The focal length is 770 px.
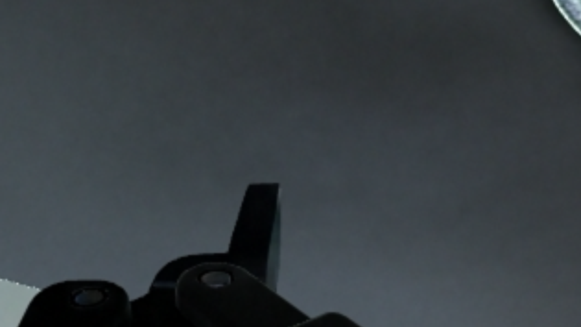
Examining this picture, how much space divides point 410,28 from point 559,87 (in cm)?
7.3

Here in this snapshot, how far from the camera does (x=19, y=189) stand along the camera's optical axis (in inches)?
17.10

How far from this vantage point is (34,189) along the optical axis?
43.3 cm

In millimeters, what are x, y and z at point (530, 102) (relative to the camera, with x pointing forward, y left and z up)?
(350, -109, 28)

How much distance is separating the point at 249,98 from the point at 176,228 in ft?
0.352

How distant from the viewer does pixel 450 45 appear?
0.336 meters

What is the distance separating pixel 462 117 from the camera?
1.183ft

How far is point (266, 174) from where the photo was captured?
0.401 metres

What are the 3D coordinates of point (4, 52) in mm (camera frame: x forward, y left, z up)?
(370, 139, 54)

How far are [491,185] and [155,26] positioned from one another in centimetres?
18.2

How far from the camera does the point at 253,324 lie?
0.104 m

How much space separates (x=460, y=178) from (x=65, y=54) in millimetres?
203

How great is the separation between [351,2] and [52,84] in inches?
6.16

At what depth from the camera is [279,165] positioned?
1.299ft

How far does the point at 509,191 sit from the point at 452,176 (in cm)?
3.0

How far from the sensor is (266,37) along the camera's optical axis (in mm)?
345

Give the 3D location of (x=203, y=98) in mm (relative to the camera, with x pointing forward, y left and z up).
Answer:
(373, 42, 32)

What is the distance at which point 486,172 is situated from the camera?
381mm
